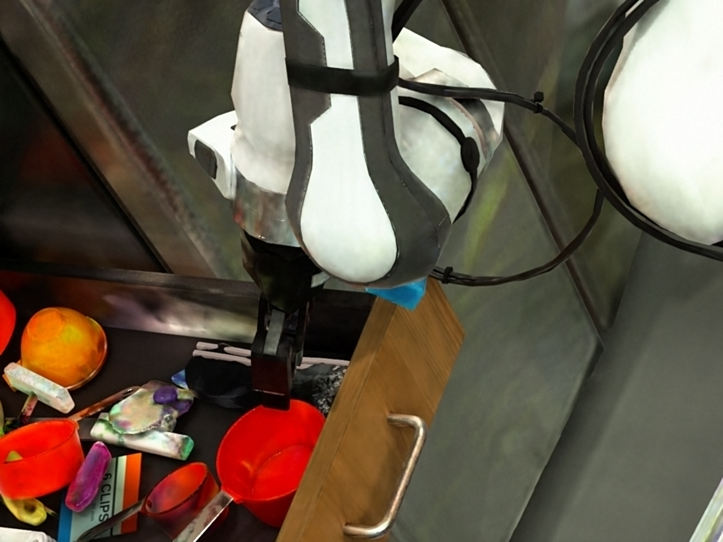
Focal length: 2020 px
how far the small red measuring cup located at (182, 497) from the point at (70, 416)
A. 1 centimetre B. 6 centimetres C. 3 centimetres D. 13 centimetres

D

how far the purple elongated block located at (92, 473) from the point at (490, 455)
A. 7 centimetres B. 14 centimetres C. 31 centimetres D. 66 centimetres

D

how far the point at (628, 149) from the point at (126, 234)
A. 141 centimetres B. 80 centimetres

B

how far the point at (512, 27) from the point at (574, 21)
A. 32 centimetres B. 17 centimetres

B

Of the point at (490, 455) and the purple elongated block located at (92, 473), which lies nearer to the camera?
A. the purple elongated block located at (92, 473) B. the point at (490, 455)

A

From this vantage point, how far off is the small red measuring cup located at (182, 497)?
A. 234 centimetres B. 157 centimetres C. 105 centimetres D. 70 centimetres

B

